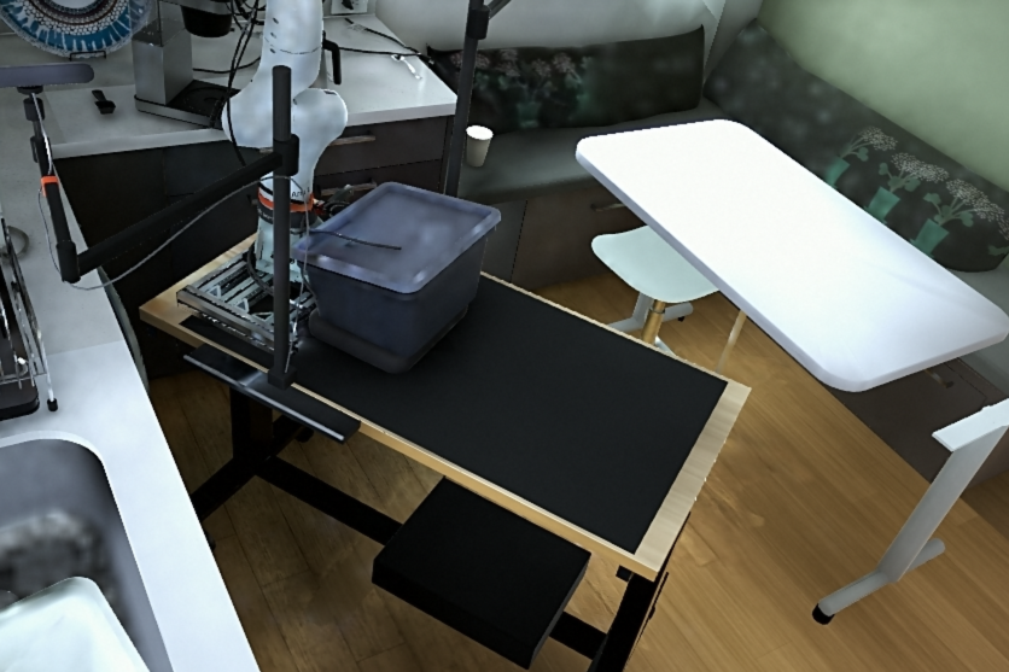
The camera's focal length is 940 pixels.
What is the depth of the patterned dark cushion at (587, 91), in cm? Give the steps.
Real size ≈ 31.4 cm
Edge pixels: (582, 44), (591, 126)
Size in pixels = √((591 − 582)² + (126 − 44)²) = 82 px
Distance = focal length × real size / size in pixels = 940 × 31.4 / 82 = 360.0 cm
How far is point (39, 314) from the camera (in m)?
1.757
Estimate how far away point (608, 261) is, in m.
2.791
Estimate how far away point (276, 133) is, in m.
1.528
